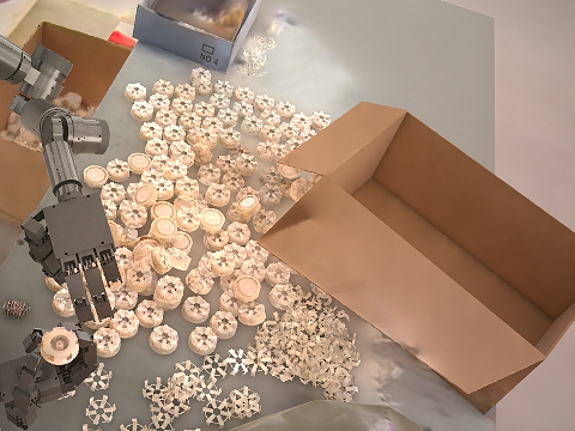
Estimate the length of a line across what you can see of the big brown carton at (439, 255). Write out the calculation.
True size ~ 75.7 cm
Opposite edges: (297, 147), (556, 344)
Size in pixels = sqrt((556 - 297)**2 + (344 - 147)**2) = 325 px
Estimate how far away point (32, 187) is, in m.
2.50
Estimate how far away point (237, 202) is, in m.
1.92
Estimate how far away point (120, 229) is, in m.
1.75
